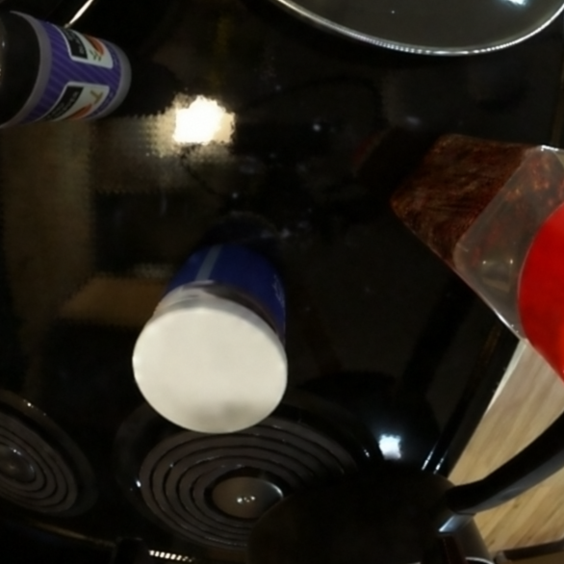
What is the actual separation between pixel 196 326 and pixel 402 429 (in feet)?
0.665

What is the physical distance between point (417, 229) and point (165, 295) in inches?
4.55

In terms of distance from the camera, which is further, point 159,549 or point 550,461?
point 159,549

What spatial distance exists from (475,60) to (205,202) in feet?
0.564

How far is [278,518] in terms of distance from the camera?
258 millimetres

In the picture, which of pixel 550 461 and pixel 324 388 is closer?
pixel 550 461

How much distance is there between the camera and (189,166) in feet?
0.677

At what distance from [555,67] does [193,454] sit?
36.2 cm

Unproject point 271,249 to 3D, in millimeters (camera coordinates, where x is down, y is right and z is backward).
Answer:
(-18, -6, -225)

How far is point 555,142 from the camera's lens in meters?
0.192

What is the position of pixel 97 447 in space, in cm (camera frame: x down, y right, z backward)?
(13.6, -15.6, -29.0)

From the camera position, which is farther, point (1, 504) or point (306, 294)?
point (1, 504)

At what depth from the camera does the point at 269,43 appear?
181mm

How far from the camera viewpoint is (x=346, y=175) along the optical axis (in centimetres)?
20.8

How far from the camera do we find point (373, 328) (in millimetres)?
244

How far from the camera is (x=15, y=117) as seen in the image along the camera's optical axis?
0.366 feet

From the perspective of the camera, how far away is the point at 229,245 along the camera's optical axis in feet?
0.714
